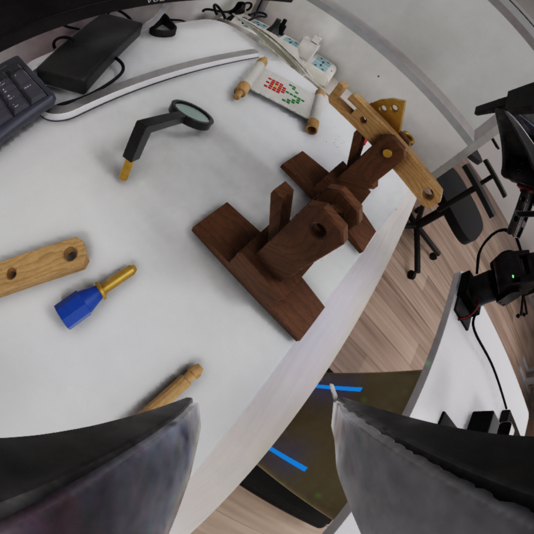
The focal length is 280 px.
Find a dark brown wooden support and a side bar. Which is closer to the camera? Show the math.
Dark brown wooden support: pixel (280, 259), depth ≈ 17.3 cm
Side bar: pixel (1, 284), depth ≈ 13.3 cm
Depths: 13.3 < 17.3
Closer: side bar
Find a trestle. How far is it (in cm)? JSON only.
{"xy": [406, 165], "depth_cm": 20.2}
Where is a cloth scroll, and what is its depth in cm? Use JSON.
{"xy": [278, 93], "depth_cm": 32.1}
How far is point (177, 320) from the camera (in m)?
0.190
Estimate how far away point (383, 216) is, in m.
0.326
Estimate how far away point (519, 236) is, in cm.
17.8
